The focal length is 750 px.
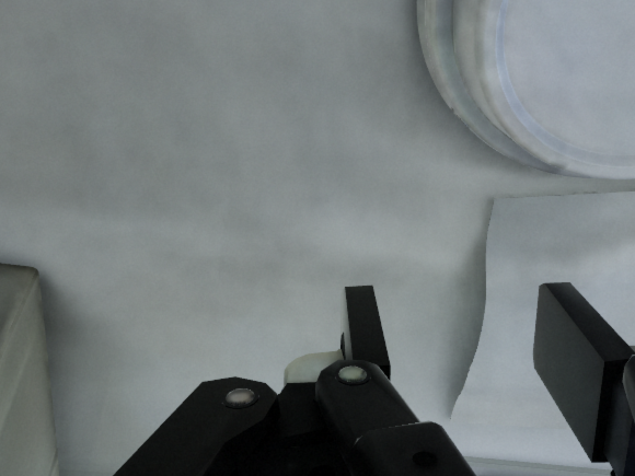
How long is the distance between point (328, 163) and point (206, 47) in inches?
1.62

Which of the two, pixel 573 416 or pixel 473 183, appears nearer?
pixel 573 416

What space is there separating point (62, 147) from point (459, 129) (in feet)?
0.314

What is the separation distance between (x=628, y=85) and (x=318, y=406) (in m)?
0.092

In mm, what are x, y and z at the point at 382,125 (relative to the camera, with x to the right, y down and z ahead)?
(15, -27, 178)

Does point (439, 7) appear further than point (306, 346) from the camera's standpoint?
No

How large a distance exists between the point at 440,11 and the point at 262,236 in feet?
0.251

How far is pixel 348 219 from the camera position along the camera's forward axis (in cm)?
19.6

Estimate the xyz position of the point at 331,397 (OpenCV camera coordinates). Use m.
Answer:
(0.002, 0.025, 0.116)

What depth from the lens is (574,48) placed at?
149 mm

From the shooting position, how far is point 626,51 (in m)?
0.150

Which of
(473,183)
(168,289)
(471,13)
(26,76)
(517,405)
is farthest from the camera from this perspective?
(517,405)

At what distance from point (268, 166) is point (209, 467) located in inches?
3.82

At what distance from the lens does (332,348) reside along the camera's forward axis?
8.92 inches

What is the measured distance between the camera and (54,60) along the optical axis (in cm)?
16.6

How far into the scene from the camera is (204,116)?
0.576 ft

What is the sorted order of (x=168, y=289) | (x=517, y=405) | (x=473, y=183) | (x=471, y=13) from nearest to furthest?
1. (x=471, y=13)
2. (x=473, y=183)
3. (x=168, y=289)
4. (x=517, y=405)

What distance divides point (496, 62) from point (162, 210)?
0.092 metres

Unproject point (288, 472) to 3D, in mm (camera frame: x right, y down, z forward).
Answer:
(-5, 36, 116)

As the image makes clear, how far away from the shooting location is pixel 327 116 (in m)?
0.176

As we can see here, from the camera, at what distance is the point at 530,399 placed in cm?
23.6

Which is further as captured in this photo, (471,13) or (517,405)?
(517,405)

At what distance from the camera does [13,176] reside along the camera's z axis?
0.186 m
